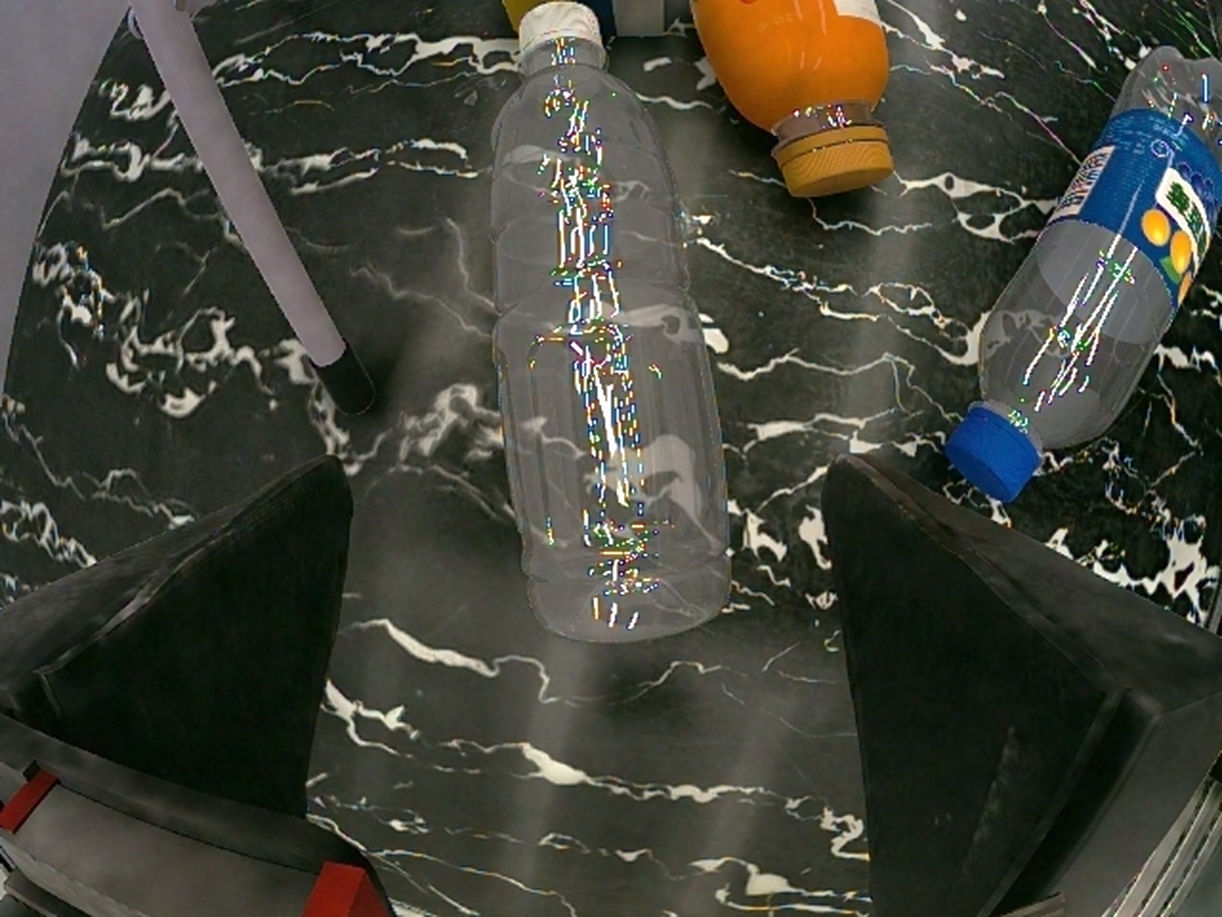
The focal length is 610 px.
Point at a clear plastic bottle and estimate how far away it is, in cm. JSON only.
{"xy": [632, 449], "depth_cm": 15.2}
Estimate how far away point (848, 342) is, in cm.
20.9
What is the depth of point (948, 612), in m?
0.066
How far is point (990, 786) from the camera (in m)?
0.053
